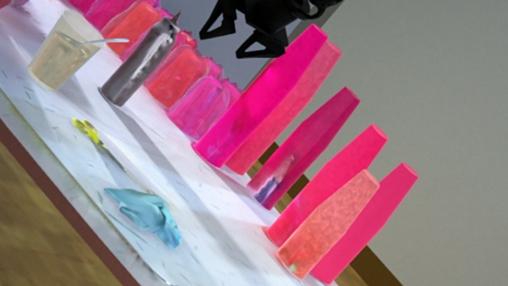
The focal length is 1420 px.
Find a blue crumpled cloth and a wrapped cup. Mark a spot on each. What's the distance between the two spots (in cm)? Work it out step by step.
Blue crumpled cloth: at (142, 203), depth ≈ 235.7 cm
Wrapped cup: at (203, 93), depth ≈ 293.3 cm
Gap across the image ≈ 25.7 cm
Depth gap = 293.3 − 235.7 = 57.6 cm
Total distance = √(gap across the image² + depth gap²) = √(25.7² + 57.6²) = 63.1 cm
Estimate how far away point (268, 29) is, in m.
2.248
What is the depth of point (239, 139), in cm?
290.0
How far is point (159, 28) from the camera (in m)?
2.716
